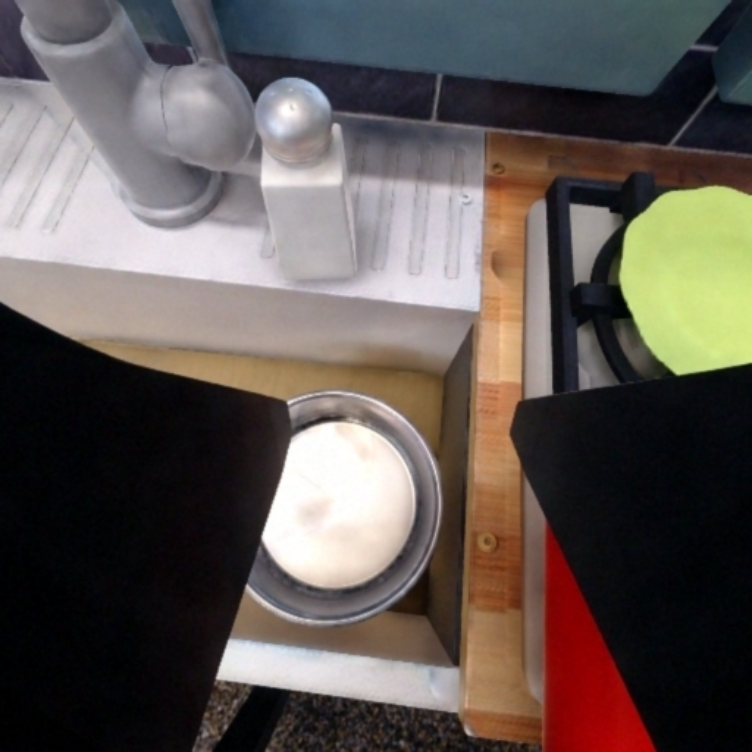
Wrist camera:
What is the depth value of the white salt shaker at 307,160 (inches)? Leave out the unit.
5.2
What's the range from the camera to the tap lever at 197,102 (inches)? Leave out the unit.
5.8
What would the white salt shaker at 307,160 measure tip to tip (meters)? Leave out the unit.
0.076
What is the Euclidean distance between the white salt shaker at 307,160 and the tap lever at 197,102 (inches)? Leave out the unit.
2.2
